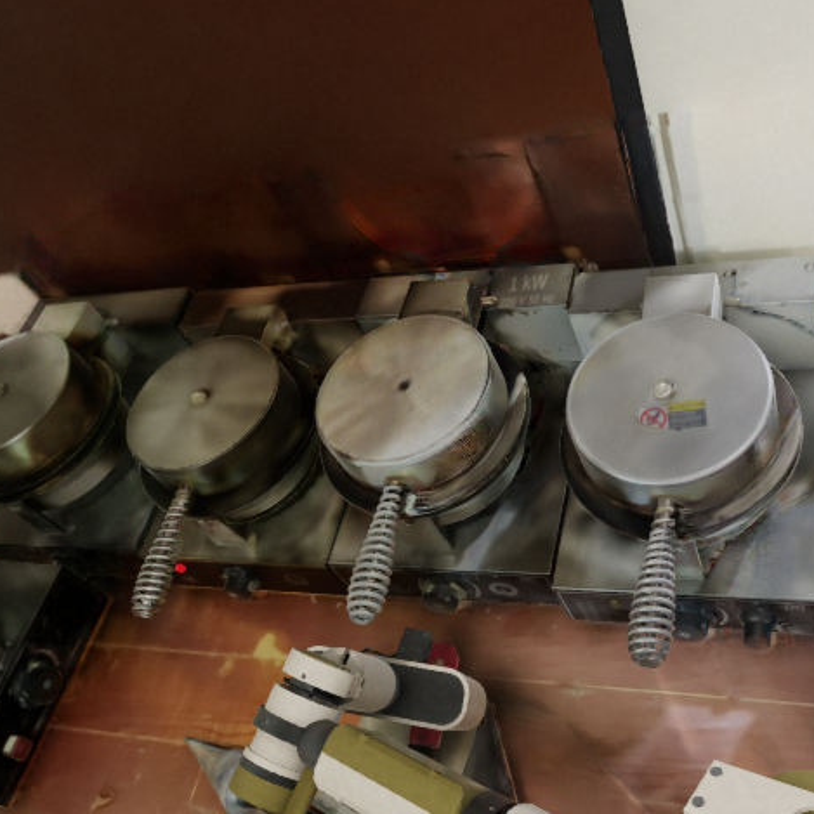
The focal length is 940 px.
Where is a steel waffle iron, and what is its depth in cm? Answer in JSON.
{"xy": [747, 535], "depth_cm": 87.1}
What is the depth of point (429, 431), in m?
0.840
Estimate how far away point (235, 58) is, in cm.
90.1
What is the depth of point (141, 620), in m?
1.150
